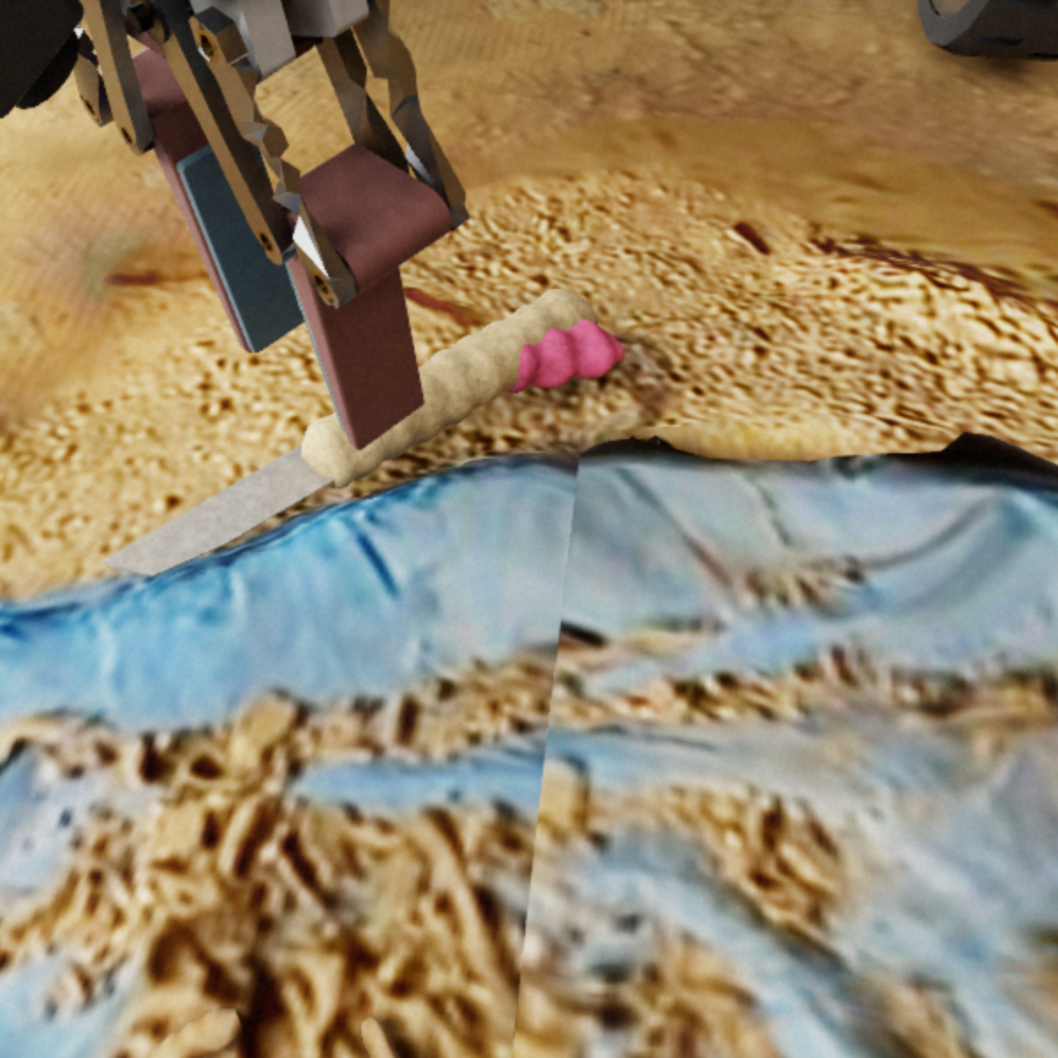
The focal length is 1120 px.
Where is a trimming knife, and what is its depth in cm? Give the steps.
Location: (559, 348)
Opposite edges: (143, 574), (597, 320)
Span in the image = √((597 - 143)² + (574 - 320)²) = 520 px
Actual span ≈ 14.7 cm
Depth = focal length × actual span / span in the image = 1120 × 14.7 / 520 = 31.7 cm
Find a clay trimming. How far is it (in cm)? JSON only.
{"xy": [212, 1027], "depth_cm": 21.2}
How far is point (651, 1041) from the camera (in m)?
0.203
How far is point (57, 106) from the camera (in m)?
0.431
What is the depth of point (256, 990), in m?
0.220
